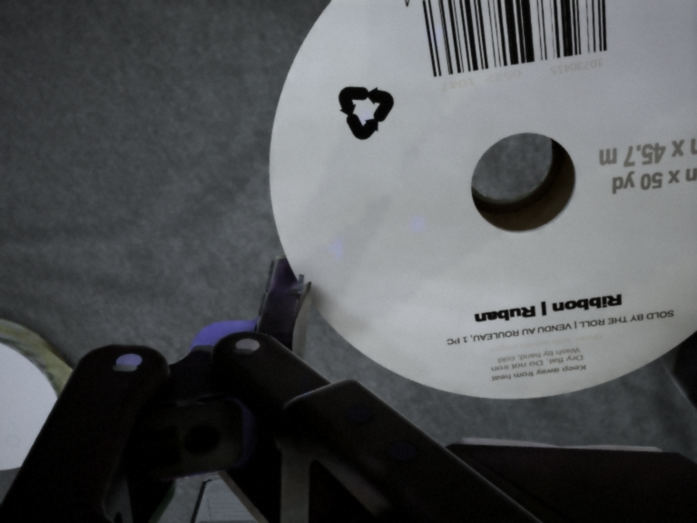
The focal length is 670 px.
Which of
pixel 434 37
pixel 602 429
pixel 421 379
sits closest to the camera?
pixel 434 37

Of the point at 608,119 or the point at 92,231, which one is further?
the point at 92,231

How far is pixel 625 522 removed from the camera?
0.272 feet

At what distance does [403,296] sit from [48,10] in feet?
0.727

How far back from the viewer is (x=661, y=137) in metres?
0.126

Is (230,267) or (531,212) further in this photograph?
(230,267)

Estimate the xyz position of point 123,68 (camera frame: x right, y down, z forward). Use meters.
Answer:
(-0.096, -0.082, 0.287)

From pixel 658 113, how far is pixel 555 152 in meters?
0.027

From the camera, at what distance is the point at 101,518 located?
7.7cm

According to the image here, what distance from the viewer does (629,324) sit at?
0.141 metres

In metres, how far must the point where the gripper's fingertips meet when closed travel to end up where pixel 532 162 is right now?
0.152

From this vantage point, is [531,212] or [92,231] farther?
[92,231]

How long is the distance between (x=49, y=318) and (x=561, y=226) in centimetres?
28.1

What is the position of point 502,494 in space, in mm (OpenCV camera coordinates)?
(18, 27, 78)

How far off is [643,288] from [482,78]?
5.5cm

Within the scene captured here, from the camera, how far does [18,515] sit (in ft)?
0.253

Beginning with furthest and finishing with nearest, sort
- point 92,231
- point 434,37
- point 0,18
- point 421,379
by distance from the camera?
point 92,231
point 0,18
point 421,379
point 434,37

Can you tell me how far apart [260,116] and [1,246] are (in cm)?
14.0

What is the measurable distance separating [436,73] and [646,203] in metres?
0.049

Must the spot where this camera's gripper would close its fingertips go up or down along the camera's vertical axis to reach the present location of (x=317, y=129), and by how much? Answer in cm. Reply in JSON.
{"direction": "up", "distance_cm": 3.1}

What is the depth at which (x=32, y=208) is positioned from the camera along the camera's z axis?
1.027ft

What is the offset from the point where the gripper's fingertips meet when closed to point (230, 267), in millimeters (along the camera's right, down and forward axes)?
(-90, -3, 155)

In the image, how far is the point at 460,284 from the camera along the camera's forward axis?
0.140 metres

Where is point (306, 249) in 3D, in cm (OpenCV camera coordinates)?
(-0.9, -0.3, 13.8)

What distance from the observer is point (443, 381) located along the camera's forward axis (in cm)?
15.0

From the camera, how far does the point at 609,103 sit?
124 millimetres

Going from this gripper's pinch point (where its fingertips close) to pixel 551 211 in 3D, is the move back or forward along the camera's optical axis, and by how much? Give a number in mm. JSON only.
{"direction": "back", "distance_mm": 25}
